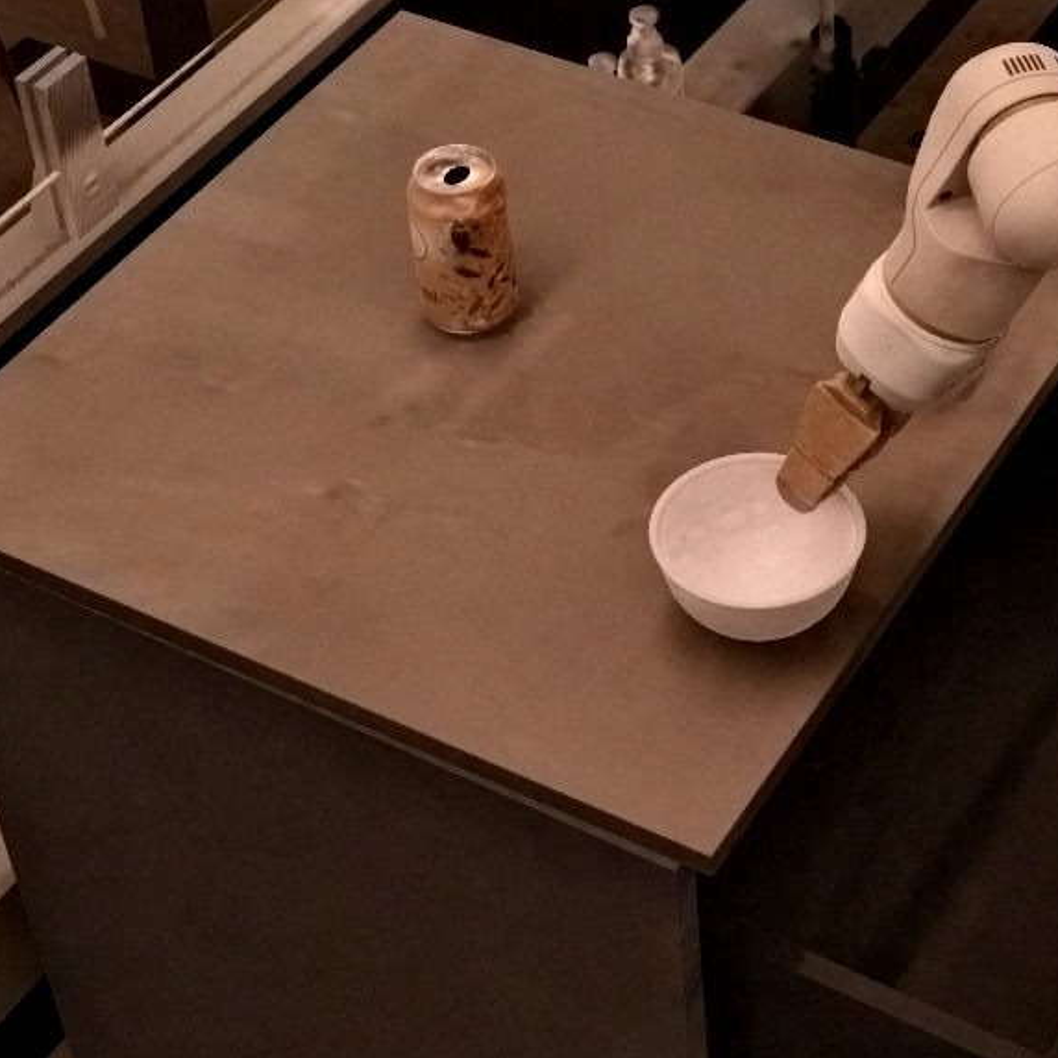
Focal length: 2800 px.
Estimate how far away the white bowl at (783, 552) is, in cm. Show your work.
True span ≈ 12.5 cm
Edge pixels: (660, 498), (845, 590)
Span in the image = sqrt((845 - 660)^2 + (590 - 498)^2) = 207 px
Depth = focal length * true span / span in the image = 2800 * 12.5 / 207 = 169.1 cm
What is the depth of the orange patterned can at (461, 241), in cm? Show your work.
True span ≈ 12.7 cm
Edge pixels: (451, 144), (472, 332)
Span in the image = sqrt((472 - 451)^2 + (332 - 144)^2) = 189 px
Depth = focal length * true span / span in the image = 2800 * 12.7 / 189 = 188.1 cm
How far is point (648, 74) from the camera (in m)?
2.670
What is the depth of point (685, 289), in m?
1.910
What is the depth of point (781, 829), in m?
1.850
